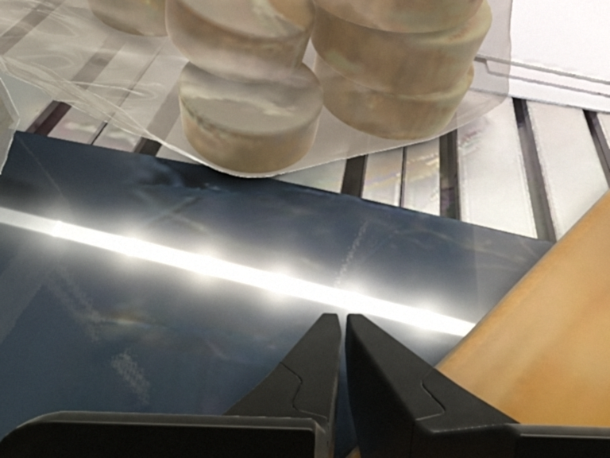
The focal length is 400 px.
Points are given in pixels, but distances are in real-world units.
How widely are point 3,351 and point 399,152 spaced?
0.153 m

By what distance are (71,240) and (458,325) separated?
4.94 inches

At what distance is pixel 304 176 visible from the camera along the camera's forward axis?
159 millimetres

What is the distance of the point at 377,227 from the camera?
0.148m

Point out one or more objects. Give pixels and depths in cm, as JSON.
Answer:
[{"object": "paper sheets", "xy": [532, 94], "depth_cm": 21.5}]

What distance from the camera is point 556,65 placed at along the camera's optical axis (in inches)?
9.01

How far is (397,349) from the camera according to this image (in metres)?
0.082

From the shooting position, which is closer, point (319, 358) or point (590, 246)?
point (319, 358)

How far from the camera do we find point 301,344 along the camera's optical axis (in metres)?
0.083

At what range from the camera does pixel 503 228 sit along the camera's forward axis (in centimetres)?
16.0

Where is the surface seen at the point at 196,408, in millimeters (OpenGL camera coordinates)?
(-28, -47, -105)

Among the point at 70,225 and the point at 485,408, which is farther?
the point at 70,225

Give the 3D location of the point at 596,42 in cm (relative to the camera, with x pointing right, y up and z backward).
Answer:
(18.1, 11.6, -25.2)

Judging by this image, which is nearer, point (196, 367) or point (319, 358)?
point (319, 358)

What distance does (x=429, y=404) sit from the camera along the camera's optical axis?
0.061 m

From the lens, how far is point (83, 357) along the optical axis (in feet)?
0.353

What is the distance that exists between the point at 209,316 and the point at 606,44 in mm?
291

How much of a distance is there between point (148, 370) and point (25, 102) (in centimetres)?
12.1
